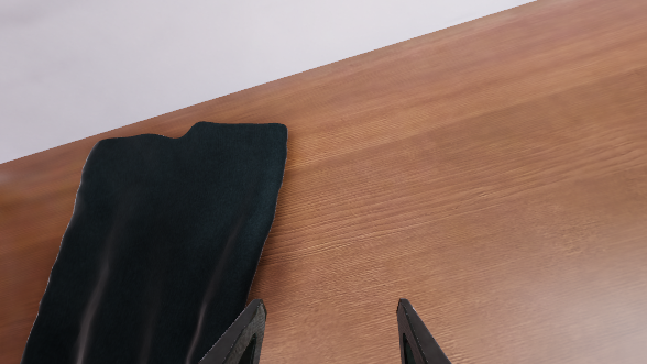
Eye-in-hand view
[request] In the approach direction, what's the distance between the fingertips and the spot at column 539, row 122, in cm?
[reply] approximately 18.6 cm
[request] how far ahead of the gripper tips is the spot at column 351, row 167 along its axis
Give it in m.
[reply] approximately 0.167 m
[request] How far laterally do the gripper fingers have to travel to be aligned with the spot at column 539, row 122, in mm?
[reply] right 218 mm
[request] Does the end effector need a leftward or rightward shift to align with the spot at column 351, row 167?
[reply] right
